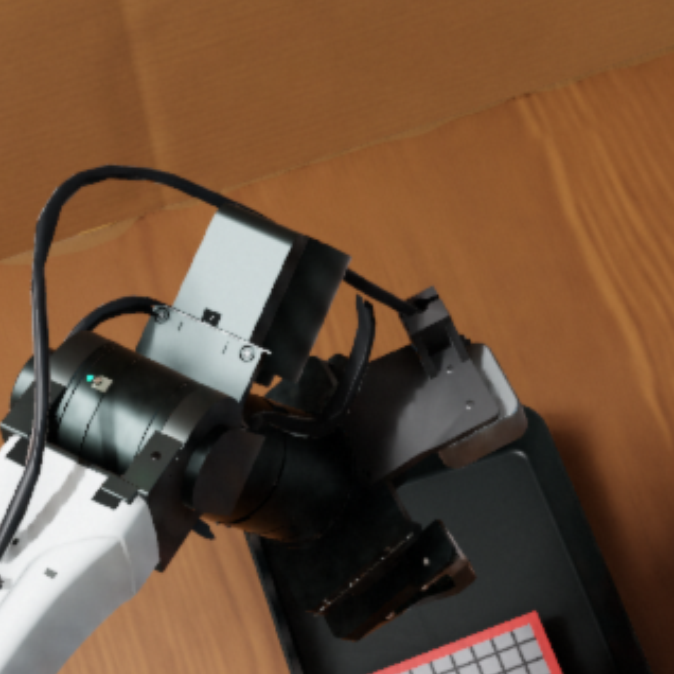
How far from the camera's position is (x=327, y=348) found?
4.903 ft

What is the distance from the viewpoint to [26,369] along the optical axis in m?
0.960

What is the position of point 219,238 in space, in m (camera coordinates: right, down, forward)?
(-0.048, -0.040, 0.994)

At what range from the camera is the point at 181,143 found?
4.958ft

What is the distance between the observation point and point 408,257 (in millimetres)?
1527

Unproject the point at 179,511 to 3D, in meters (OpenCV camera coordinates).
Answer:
(-0.061, 0.067, 0.945)

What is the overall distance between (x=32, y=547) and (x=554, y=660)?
508 millimetres

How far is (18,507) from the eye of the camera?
891 mm

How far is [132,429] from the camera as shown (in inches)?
36.57

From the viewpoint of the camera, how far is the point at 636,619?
1.378 meters

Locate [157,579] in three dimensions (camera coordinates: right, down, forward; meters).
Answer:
(-0.103, 0.140, 1.416)

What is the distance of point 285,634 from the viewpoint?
1.354 metres

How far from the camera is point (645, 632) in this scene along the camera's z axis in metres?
1.374
